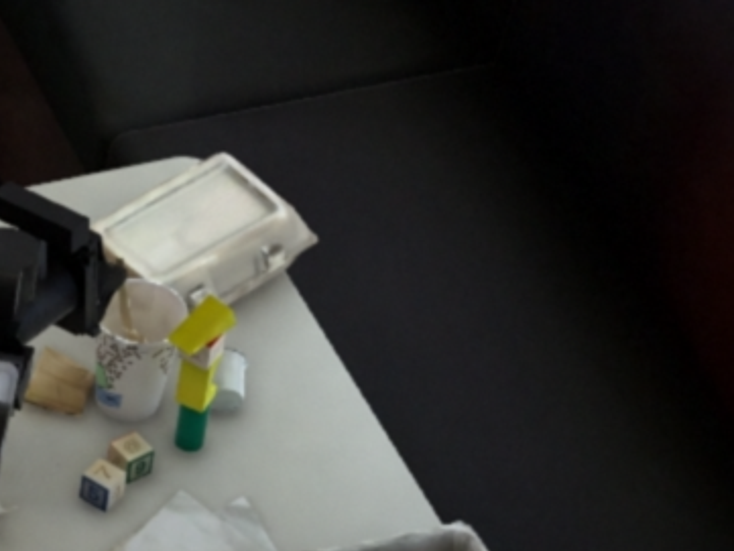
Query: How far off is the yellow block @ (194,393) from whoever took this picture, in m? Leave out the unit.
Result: 4.33
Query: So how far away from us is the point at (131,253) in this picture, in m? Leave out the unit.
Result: 4.46
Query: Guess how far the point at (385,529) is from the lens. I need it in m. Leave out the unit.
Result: 4.35
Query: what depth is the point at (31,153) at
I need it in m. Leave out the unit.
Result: 5.56
